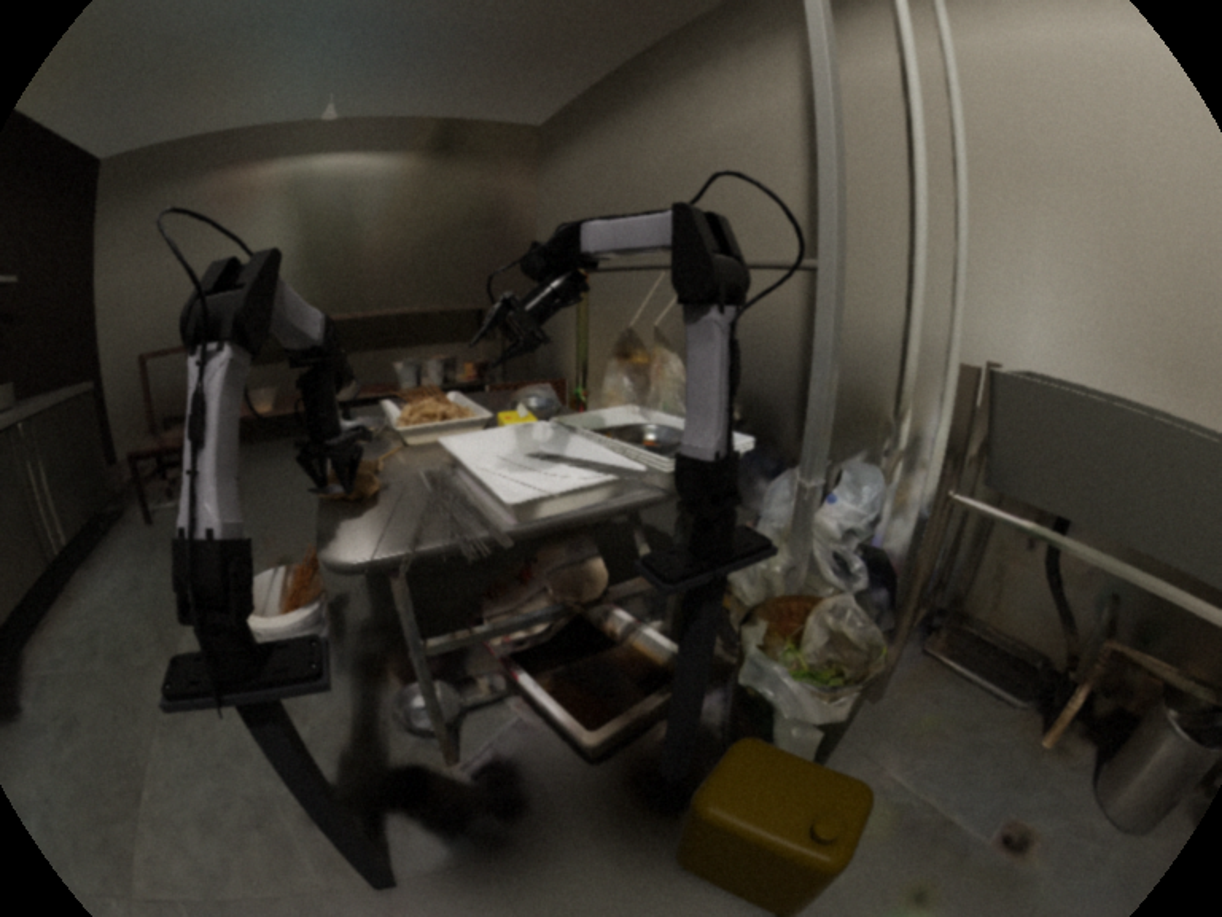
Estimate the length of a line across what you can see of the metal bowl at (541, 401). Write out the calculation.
Actual size ≈ 15.0 cm
Edge pixels: (511, 401), (559, 401)
Size in pixels = 559 - 511 = 48 px
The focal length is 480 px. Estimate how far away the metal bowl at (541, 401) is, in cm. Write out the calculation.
Depth = focal length · actual size / size in pixels = 480 · 15.0 / 48 = 150.0 cm
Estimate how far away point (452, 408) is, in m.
1.25
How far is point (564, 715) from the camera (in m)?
0.83
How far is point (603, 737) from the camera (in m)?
0.78
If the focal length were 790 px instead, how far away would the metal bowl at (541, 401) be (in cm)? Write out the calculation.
Depth = focal length · actual size / size in pixels = 790 · 15.0 / 48 = 246.9 cm
